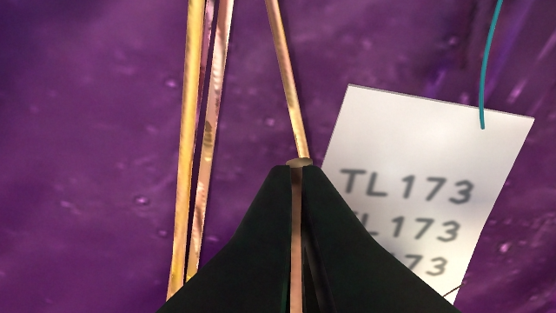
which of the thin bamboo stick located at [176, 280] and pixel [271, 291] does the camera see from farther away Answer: The thin bamboo stick located at [176, 280].
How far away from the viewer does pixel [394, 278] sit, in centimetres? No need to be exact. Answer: 8 cm.
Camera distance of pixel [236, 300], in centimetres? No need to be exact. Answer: 7 cm.
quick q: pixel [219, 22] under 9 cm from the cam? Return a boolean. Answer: False
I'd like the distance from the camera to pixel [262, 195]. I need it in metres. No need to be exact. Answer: 0.10 m.
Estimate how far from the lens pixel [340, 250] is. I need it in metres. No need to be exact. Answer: 0.08 m.
